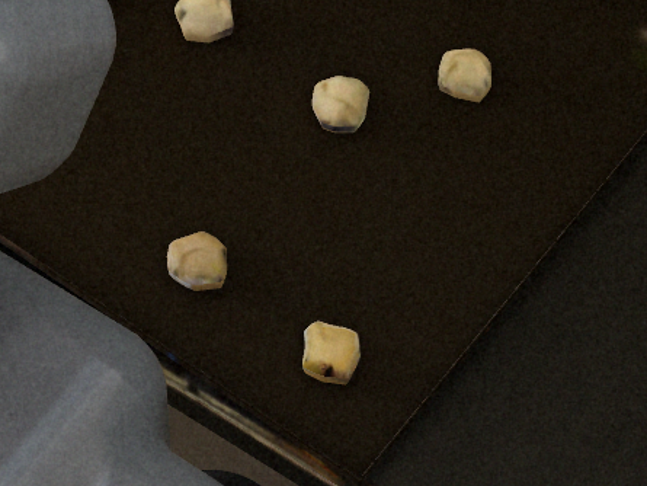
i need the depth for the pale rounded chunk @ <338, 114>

238 centimetres.

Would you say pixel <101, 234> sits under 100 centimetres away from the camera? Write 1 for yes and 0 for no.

0

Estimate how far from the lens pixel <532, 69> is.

242 centimetres.

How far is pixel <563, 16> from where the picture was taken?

244 centimetres.

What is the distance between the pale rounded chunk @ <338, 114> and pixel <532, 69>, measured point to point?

15 centimetres.

